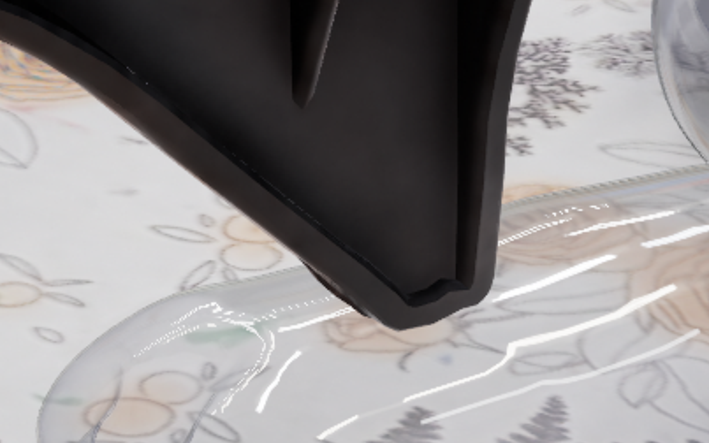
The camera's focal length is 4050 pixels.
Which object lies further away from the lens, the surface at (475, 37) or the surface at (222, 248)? the surface at (222, 248)
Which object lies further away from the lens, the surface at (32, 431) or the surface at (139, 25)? the surface at (32, 431)
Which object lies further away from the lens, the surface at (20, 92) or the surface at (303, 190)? the surface at (20, 92)
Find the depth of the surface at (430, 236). 42.1cm
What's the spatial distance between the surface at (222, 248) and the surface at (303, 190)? 21.1cm
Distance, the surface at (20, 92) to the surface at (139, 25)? 28.7cm
